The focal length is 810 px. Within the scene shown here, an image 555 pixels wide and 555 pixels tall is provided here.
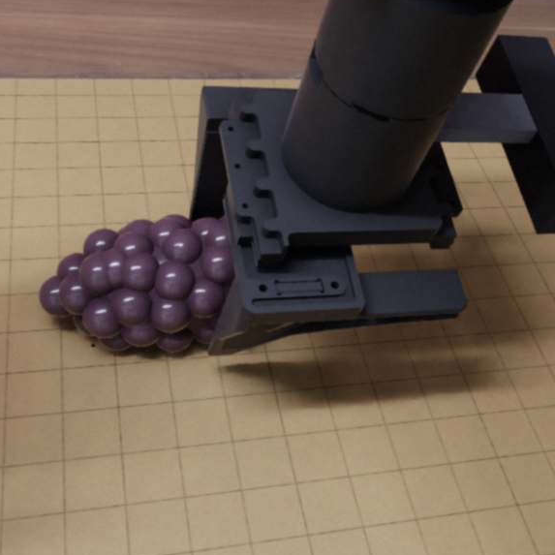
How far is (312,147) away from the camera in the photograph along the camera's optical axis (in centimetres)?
30.7

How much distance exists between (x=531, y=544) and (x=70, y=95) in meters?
0.40

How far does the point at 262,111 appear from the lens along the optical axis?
1.130 ft

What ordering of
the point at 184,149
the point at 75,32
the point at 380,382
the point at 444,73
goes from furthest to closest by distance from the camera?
the point at 75,32 → the point at 184,149 → the point at 380,382 → the point at 444,73

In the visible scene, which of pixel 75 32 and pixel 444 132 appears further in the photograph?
pixel 75 32

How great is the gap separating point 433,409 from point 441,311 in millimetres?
84

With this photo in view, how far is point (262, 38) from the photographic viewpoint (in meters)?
0.64

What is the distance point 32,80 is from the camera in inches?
21.84

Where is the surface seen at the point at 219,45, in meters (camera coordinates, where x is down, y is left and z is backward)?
(-0.178, 0.044, -0.620)

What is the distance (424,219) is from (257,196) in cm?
7.0

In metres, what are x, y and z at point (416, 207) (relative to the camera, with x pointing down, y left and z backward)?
(-0.029, -0.058, -0.335)

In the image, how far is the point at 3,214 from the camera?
46.4 centimetres

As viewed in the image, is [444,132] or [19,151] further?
[19,151]

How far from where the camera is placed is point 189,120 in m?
0.55

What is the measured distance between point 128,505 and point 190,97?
1.013ft

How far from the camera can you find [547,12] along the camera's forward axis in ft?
2.39

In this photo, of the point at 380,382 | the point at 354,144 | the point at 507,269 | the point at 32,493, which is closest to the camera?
the point at 354,144

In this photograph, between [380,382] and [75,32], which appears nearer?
[380,382]

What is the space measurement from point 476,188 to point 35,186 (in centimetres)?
28.0

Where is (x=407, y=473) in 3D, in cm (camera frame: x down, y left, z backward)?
(9.2, -6.1, -37.8)

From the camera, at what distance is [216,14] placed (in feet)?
2.14

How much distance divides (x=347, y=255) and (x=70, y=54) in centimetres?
34.2

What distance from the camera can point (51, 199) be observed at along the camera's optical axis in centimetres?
47.8
